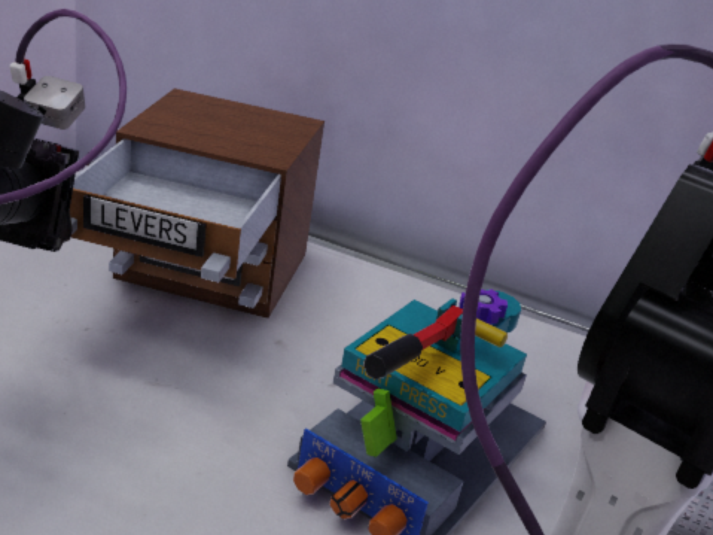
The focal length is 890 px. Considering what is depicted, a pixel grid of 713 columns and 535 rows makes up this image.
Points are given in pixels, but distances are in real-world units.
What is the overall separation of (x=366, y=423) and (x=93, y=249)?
22.15 inches

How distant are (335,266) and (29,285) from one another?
0.418 m

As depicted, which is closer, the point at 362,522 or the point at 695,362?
the point at 695,362

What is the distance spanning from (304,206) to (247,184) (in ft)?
0.440

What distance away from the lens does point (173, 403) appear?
3.146 feet

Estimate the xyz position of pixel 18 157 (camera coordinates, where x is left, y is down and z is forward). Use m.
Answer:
(0.277, -0.090, 0.718)

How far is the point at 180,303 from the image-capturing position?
1.128 m

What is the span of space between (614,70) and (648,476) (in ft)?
0.650

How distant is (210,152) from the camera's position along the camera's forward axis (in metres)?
1.039

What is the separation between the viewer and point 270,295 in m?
1.111

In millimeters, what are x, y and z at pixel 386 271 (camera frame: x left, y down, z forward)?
(-42, 6, 1280)

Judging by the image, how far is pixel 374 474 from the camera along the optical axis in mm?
829

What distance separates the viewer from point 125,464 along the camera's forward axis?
0.869 m

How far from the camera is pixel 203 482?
865 mm

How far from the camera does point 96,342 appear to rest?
3.381 feet

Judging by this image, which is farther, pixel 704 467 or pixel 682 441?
pixel 682 441

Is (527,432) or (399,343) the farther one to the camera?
(527,432)

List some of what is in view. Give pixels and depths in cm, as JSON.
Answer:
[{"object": "dial plate", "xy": [405, 499], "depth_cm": 81.7}, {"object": "chest", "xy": [252, 191], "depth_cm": 107.2}, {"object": "long lever", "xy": [393, 350], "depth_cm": 76.9}, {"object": "platen", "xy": [441, 431], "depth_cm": 82.1}]
